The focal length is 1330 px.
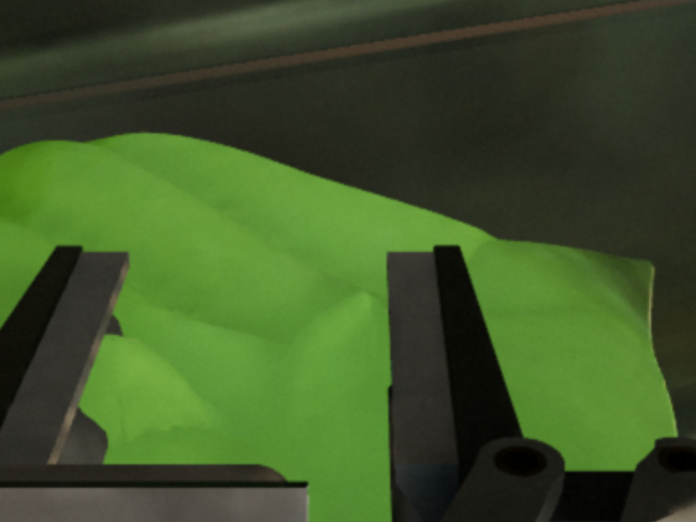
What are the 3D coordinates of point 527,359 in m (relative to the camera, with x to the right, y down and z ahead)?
(0.028, 0.015, 0.208)

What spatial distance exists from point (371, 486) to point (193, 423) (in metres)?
0.029

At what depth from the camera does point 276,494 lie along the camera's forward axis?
0.259 feet

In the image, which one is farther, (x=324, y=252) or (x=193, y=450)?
(x=324, y=252)

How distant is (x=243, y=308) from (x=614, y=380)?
0.063 m

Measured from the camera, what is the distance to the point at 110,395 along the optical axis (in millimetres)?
193

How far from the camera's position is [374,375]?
8.19 inches

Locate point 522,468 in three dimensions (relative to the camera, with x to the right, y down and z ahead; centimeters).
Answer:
(2.0, 2.3, 15.1)

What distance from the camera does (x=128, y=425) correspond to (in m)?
0.197

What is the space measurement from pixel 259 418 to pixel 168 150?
7.5cm

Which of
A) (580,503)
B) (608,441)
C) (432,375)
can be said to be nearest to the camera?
(580,503)

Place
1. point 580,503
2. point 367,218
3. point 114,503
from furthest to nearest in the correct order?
point 367,218 > point 580,503 > point 114,503

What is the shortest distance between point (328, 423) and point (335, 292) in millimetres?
27

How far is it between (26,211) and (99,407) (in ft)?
0.238

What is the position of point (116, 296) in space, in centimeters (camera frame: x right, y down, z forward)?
(-3.5, 0.5, 20.4)

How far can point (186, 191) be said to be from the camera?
24.9 centimetres

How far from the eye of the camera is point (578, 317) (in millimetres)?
224

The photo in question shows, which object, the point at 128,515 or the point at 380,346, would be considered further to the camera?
the point at 380,346

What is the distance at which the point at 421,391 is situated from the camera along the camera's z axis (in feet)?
0.573

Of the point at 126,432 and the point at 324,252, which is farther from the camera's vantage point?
the point at 324,252

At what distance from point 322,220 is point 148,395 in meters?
0.060

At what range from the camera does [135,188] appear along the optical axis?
0.243 meters

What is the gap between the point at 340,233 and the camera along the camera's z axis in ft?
0.789
